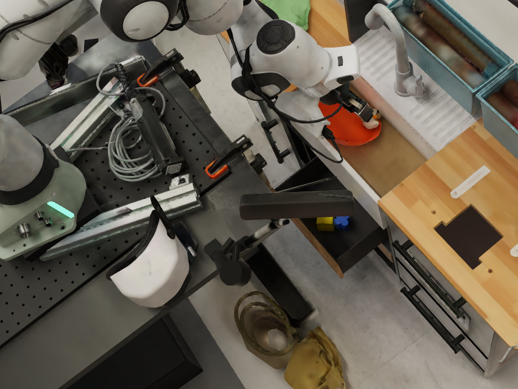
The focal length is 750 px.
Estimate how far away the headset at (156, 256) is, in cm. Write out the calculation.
True span ≈ 14.2 cm
Opposite edges: (132, 300), (173, 228)
Span in pixels = √((173 − 132)² + (300 − 228)²) = 83 px
Depth = focal length × true span ÷ span in pixels = 750 × 14.2 ÷ 83 = 128.3 cm
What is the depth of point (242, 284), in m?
1.252
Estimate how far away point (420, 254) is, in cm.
157.3
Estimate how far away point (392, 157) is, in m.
1.653
